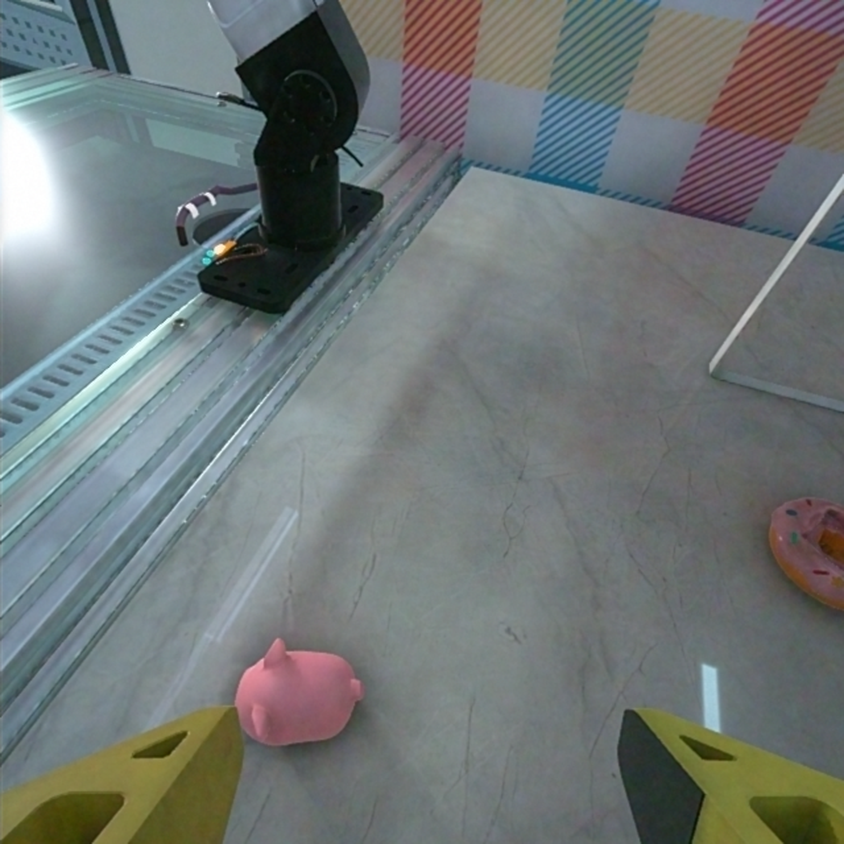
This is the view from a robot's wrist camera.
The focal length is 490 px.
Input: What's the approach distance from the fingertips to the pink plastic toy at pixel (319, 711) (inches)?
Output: Approximately 2.6 inches
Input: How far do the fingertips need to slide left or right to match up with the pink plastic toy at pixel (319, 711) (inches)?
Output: 1.5 inches to the left
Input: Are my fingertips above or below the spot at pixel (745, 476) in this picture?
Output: Below
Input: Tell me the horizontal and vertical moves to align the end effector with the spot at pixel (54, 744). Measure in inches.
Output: 5.5 inches to the left and 3.7 inches down
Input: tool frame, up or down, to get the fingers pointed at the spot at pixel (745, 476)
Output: Down
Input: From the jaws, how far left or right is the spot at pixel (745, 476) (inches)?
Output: 7.7 inches to the right
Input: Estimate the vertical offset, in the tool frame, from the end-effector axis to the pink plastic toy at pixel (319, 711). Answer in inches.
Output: 3.0 inches down
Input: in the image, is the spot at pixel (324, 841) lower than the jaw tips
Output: Yes
